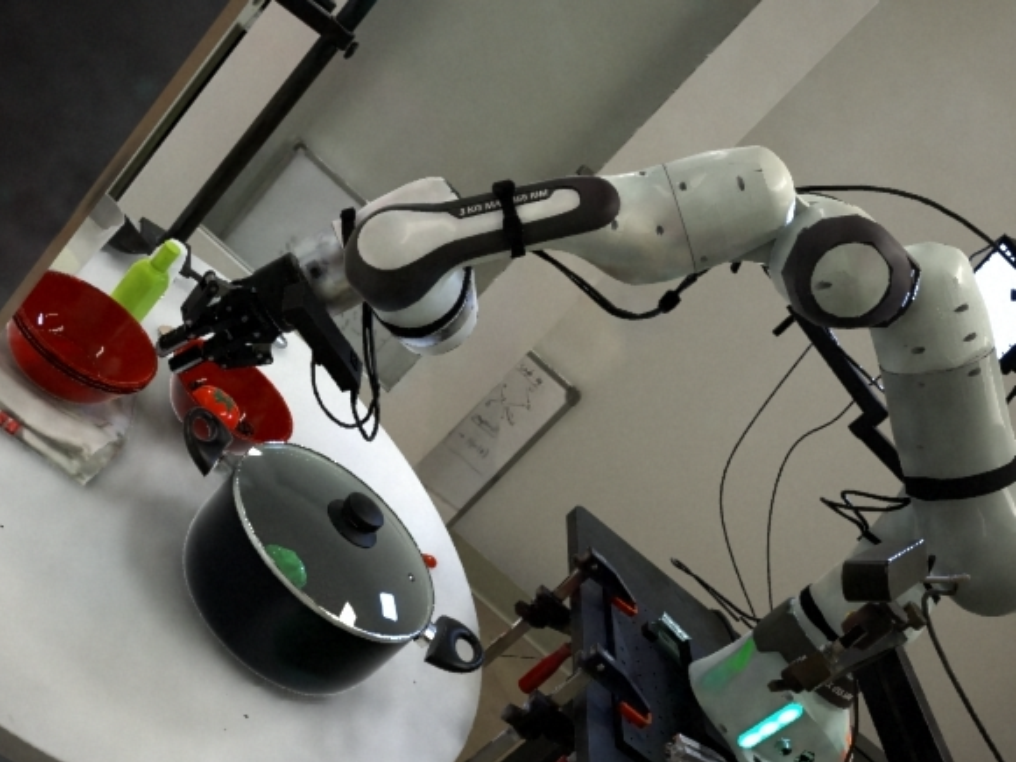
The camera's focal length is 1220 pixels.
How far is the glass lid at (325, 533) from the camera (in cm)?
118.6
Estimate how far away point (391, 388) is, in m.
2.864
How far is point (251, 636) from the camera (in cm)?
112.1
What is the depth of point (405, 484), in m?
1.647
